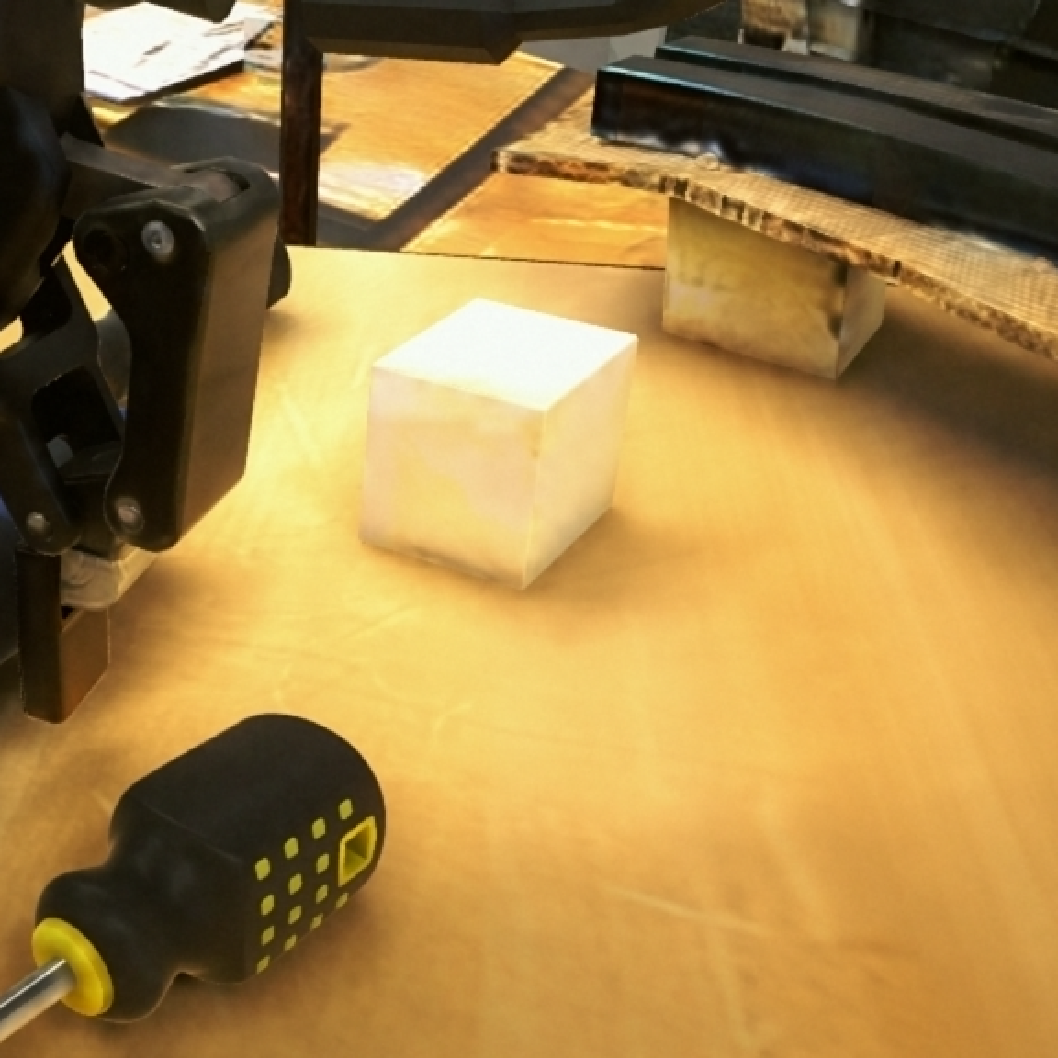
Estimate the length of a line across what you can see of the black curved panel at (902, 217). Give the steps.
True size ≈ 7.9 cm
Edges: (872, 335), (937, 81)
Size in the image = sqrt((937 - 872)^2 + (335 - 81)^2) = 262 px
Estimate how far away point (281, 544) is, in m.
0.38
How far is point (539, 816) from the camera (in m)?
0.30
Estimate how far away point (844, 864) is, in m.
0.29
